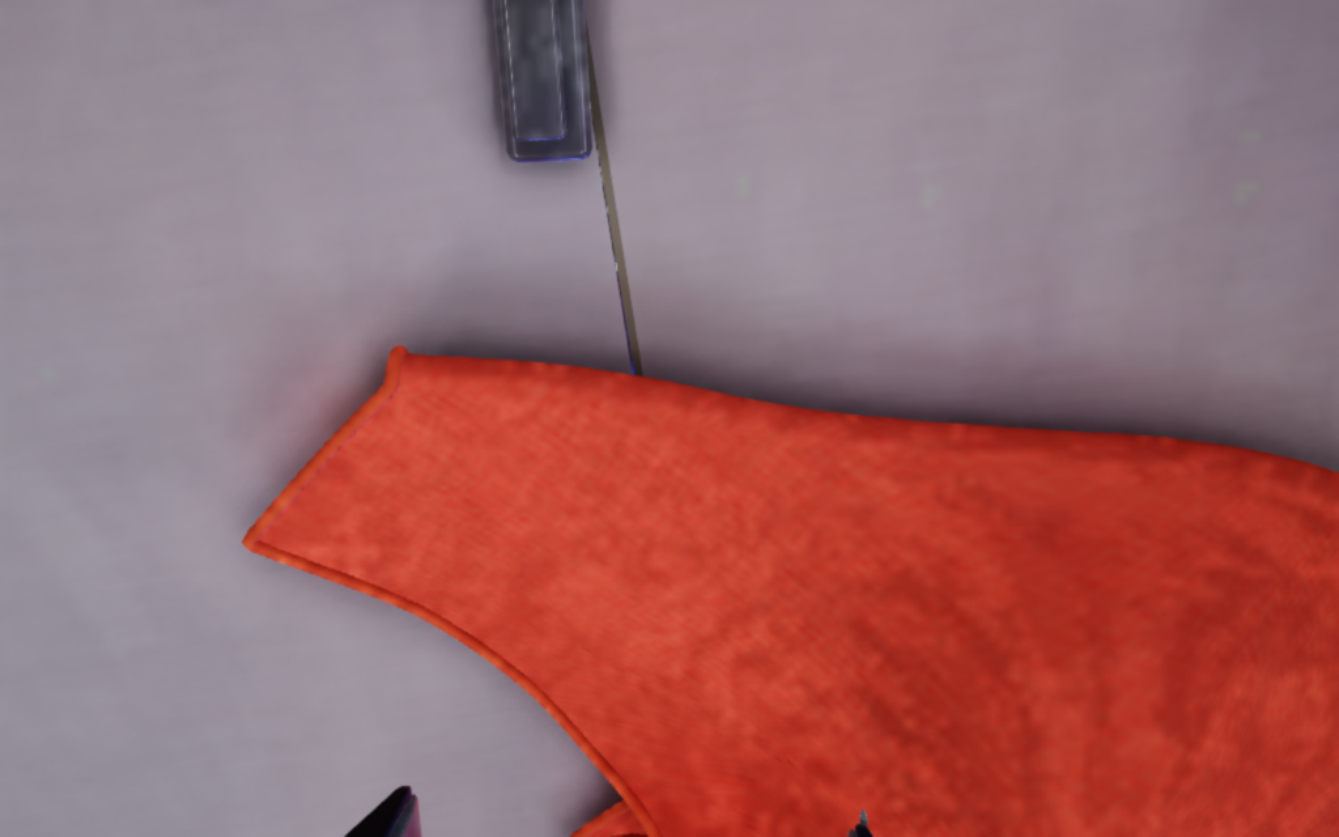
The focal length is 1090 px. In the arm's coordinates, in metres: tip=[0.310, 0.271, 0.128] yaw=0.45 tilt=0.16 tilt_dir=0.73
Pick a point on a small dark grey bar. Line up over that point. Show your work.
Small dark grey bar: at (530, 42)
Where the gripper would land: (608, 476)
Offset right in the picture: about -0.011 m
Offset up in the picture: about 0.069 m
Picture right, in the arm's axes = (cos(yaw), sin(yaw)) = (cos(0.45), sin(0.45)) = (0.900, 0.435)
Picture up, in the arm's axes = (-sin(yaw), cos(yaw)) = (-0.435, 0.900)
Move = offset right * picture right + offset up * picture up = -0.011 * (0.900, 0.435) + 0.069 * (-0.435, 0.900) = (-0.040, 0.057) m
New position = tip + move = (0.310, 0.271) + (-0.040, 0.057) = (0.270, 0.328) m
Distance to move = sqrt((-0.040)^2 + 0.057^2) = 0.070 m
Lined up to begin with (within 0.02 m)? 0.070 >= 0.02, so no
